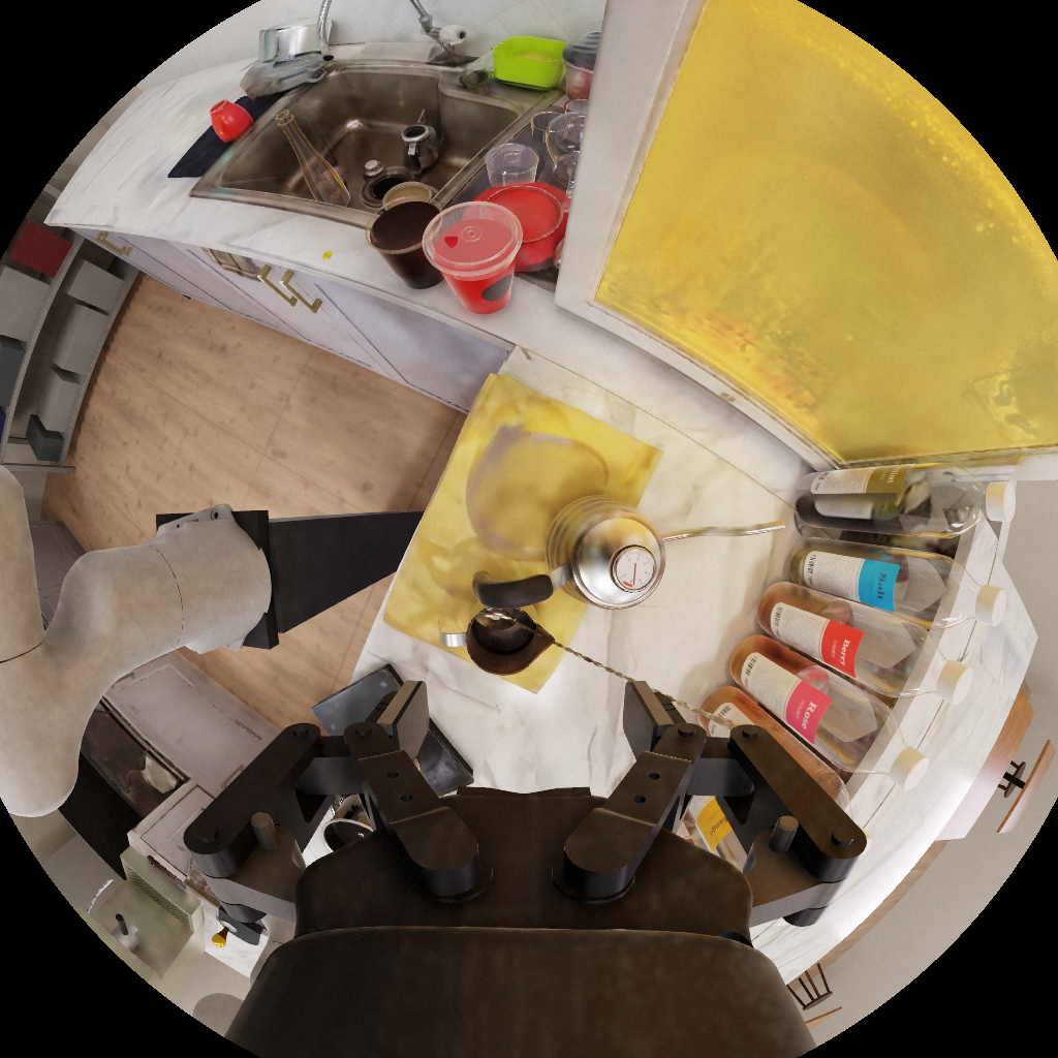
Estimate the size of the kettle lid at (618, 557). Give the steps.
Actual size ≈ 7.2 cm
Endpoints: (618, 517), (618, 603)
Size in pixels = 603 - 517 = 86 px
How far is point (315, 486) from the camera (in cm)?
124.5
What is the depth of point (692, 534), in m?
0.396
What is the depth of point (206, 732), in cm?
100.6
